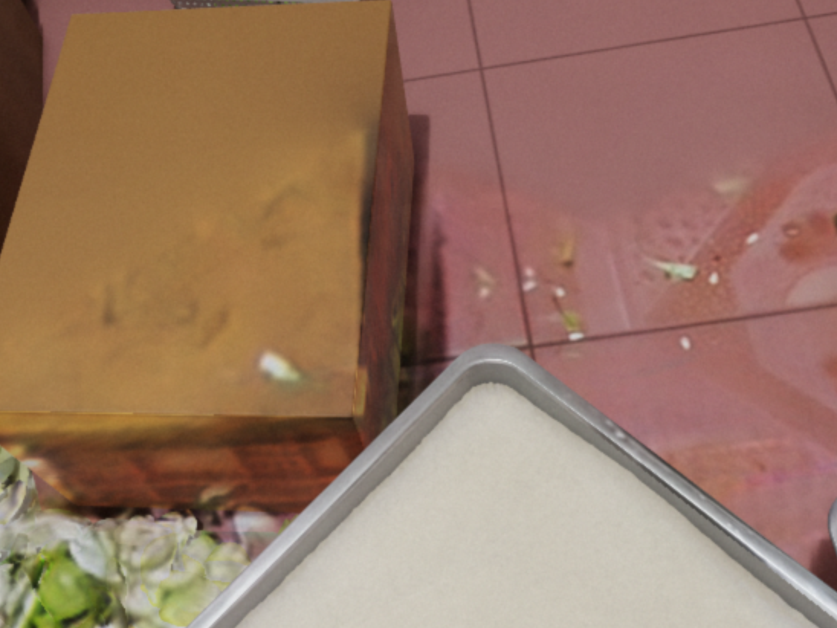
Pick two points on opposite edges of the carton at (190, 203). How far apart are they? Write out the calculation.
Actual span ~ 50.1 cm
Endpoints: (169, 508), (204, 7)
Span in pixels = sqrt((204 - 169)**2 + (508 - 7)**2) = 502 px
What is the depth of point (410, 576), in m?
0.628
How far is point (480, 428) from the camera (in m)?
0.668
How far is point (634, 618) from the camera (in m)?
0.597
